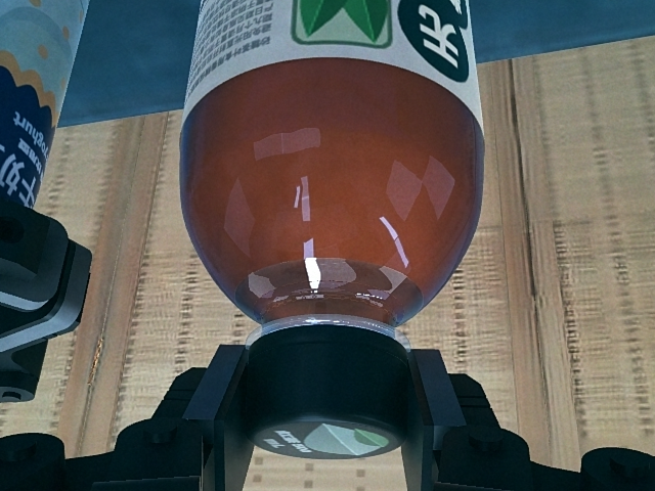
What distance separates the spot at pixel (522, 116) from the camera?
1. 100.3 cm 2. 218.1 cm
1
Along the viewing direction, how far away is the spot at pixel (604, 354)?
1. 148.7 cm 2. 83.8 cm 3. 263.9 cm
2
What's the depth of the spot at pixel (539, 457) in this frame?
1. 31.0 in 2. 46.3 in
1
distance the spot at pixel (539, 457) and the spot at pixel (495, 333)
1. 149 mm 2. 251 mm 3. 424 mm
1
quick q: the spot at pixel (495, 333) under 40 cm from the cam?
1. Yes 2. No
2
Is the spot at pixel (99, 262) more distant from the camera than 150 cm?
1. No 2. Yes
1
